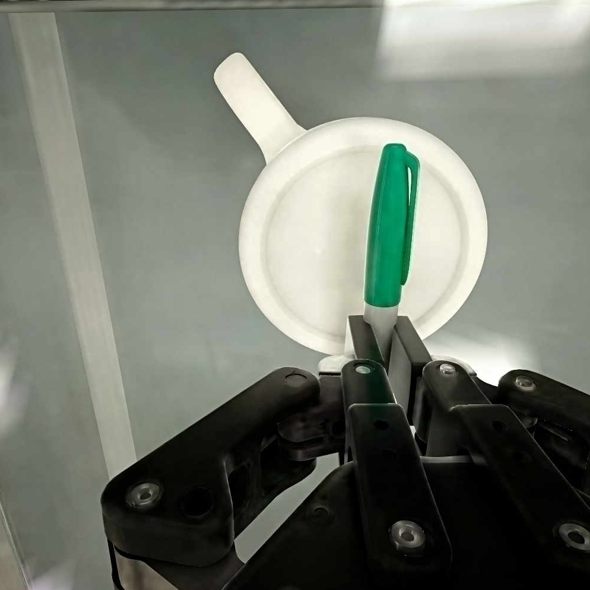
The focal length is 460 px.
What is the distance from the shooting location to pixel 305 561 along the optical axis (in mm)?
73

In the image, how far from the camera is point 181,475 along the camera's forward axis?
0.086m

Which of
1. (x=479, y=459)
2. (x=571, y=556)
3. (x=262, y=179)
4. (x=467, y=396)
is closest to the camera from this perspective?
(x=571, y=556)

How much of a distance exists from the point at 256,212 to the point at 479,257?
88 millimetres

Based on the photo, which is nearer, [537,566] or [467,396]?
[537,566]

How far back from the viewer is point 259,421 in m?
0.103

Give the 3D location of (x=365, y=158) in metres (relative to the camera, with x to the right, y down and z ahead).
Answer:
(0.026, -0.050, 0.169)

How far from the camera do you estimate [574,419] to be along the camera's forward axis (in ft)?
0.350

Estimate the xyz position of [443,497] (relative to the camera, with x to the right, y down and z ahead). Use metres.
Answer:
(0.027, 0.037, 0.085)

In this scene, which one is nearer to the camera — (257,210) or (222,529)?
(222,529)

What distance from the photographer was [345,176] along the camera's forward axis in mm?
171

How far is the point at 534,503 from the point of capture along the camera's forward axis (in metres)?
0.076

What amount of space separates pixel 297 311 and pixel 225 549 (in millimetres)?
120

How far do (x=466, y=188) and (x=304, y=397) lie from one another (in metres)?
0.106

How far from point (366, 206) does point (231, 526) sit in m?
0.126

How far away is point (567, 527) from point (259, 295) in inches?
5.28

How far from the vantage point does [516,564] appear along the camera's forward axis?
73mm

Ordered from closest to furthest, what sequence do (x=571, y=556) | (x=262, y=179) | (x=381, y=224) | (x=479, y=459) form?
(x=571, y=556)
(x=479, y=459)
(x=381, y=224)
(x=262, y=179)

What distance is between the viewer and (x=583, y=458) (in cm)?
11.4

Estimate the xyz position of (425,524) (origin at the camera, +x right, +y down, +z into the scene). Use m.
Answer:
(0.020, 0.035, 0.072)

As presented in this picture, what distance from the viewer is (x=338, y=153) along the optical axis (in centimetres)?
16.7

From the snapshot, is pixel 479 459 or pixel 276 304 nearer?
pixel 479 459

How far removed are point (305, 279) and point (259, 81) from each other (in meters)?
0.085
